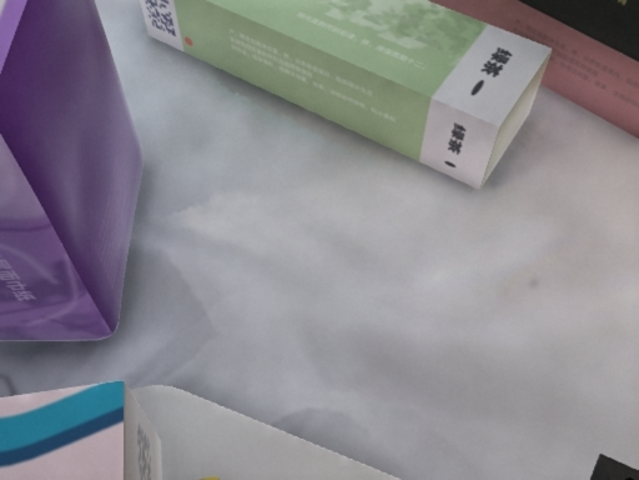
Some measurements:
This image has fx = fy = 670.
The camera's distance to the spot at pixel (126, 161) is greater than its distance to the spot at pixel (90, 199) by 4 cm.
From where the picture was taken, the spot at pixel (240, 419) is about 20 cm away.
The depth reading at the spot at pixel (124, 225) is 26 cm.
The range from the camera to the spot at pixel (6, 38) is 17 cm.
